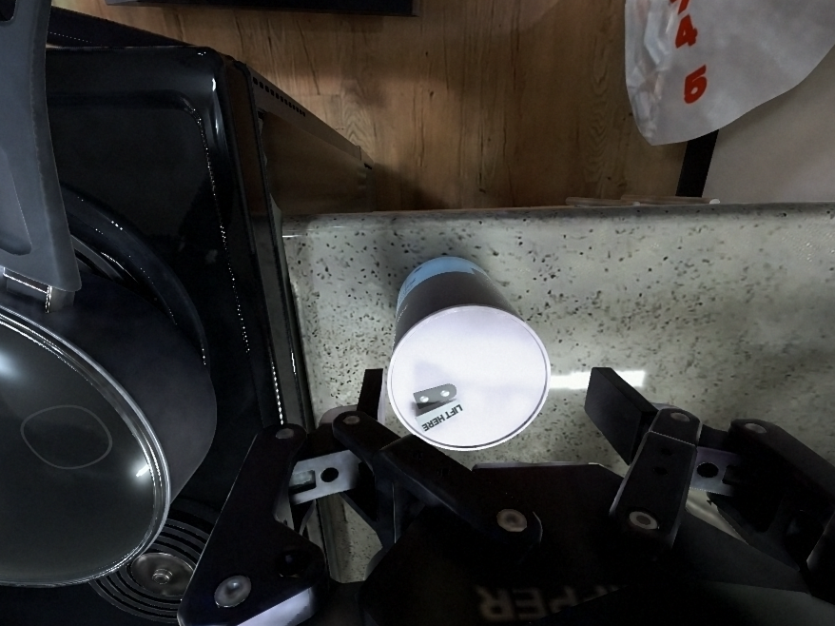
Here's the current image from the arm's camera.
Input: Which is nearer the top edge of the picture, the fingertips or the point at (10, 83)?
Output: The point at (10, 83) is nearer the top of the picture than the fingertips.
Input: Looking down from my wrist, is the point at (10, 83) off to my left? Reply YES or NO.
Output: YES
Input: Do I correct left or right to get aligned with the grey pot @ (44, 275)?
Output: Left, judging by the image.
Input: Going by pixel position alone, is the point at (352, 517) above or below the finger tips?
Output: The point at (352, 517) appears below the finger tips in the image.
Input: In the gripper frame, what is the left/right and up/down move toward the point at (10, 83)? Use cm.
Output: It's 16.9cm left and 11.0cm up in the gripper's frame.
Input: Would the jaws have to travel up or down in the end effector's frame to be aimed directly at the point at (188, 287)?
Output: In the gripper frame, the vertical direction toward the point at (188, 287) is up.
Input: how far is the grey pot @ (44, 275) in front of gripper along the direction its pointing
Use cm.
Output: 2.5cm.
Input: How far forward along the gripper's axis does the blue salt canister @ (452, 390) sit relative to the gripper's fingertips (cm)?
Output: Roughly 2.5cm.
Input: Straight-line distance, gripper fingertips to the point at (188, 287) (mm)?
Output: I estimate 221mm.
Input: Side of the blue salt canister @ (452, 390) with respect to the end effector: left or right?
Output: Easy: left.
